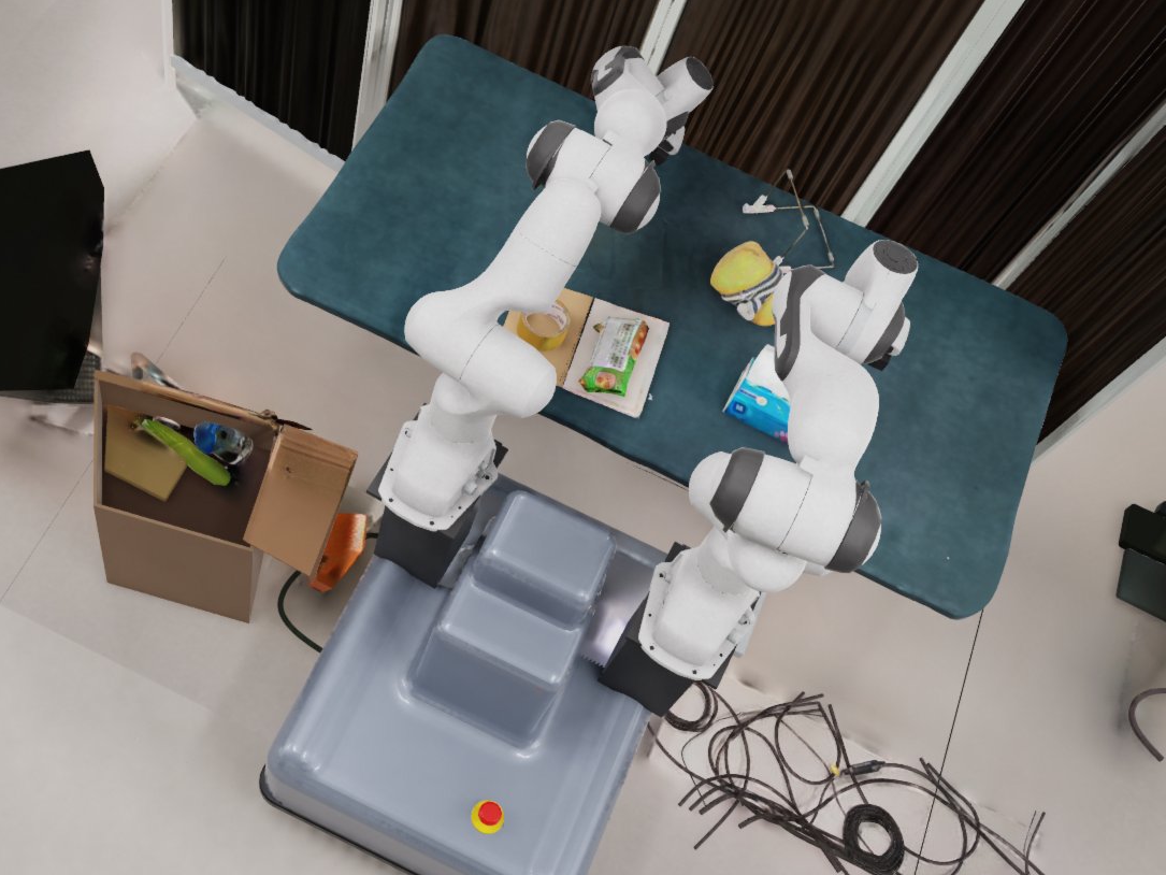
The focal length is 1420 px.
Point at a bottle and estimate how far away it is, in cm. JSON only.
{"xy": [218, 444], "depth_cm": 286.0}
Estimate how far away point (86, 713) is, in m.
2.904
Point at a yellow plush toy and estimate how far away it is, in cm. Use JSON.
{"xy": [748, 262], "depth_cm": 266.5}
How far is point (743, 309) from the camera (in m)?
2.657
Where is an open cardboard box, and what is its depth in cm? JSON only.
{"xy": [292, 481], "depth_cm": 279.1}
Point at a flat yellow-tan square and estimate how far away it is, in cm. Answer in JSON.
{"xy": [134, 442], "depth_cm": 288.8}
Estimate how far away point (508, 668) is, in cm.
241.0
